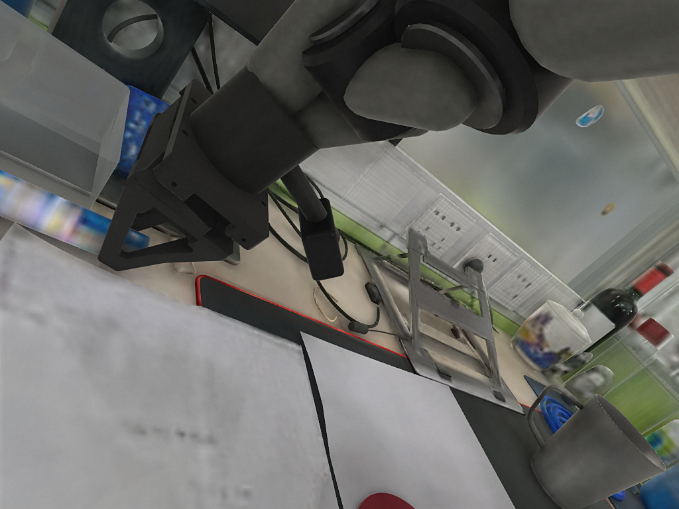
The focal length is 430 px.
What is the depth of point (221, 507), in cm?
20.2
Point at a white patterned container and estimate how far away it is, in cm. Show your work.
Location: (557, 344)
Opposite edges: (525, 363), (565, 323)
Span in the image = √((565 - 525)² + (363 - 323)²) = 57 px
Physical span ≈ 10.4 cm
Distance = focal length · physical span / span in the image = 430 · 10.4 / 57 = 78.5 cm
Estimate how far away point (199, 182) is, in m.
0.200
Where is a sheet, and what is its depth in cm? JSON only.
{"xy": [403, 429], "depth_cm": 35.3}
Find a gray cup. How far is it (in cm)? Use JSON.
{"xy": [589, 461], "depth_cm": 42.0}
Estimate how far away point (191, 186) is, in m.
0.201
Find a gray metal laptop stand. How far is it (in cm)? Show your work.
Location: (462, 380)
Opposite edges: (405, 235), (483, 400)
Span in the image = √((483 - 405)² + (400 - 235)²) = 183 px
Physical span ≈ 22.6 cm
Distance = focal length · physical span / span in the image = 430 · 22.6 / 183 = 53.1 cm
